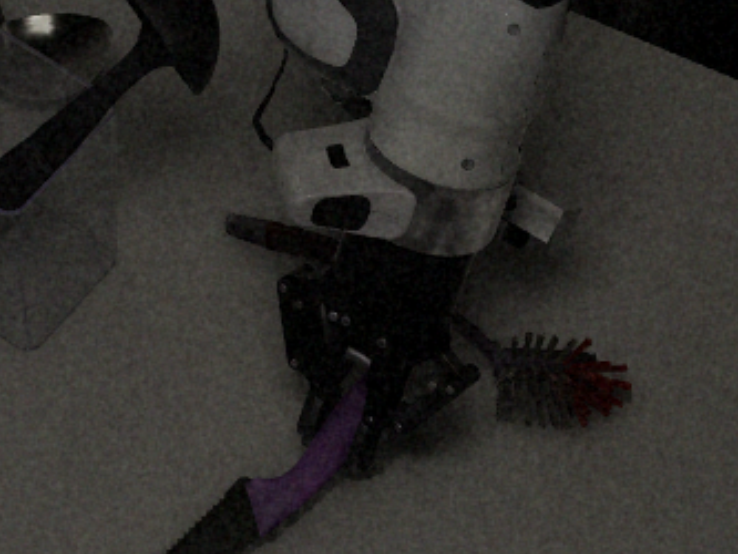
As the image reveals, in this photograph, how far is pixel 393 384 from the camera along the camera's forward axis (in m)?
1.918

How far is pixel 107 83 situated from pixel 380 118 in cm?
18.3

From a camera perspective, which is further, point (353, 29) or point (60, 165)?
point (60, 165)

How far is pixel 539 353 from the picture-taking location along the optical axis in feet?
6.494

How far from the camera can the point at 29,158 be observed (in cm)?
194.2

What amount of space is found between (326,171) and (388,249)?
59 millimetres

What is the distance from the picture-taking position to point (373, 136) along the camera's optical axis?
1.819 metres

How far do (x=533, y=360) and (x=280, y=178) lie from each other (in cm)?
23.8

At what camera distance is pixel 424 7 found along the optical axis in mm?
1766

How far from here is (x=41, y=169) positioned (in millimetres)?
1940

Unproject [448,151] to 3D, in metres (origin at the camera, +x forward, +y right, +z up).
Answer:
(1.793, 0.043, 0.068)

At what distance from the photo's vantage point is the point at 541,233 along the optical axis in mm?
1901

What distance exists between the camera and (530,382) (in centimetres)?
199.2

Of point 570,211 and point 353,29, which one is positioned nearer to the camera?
point 353,29

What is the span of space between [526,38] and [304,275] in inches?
9.40

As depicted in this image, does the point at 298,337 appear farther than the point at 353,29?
Yes

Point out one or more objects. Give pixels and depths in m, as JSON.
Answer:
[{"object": "black ladle", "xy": [173, 1], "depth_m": 1.807}, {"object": "silver ladle", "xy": [47, 32], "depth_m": 2.044}, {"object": "knife", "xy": [220, 546], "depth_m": 1.921}]

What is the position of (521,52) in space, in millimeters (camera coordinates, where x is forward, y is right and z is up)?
(1759, 82, 120)
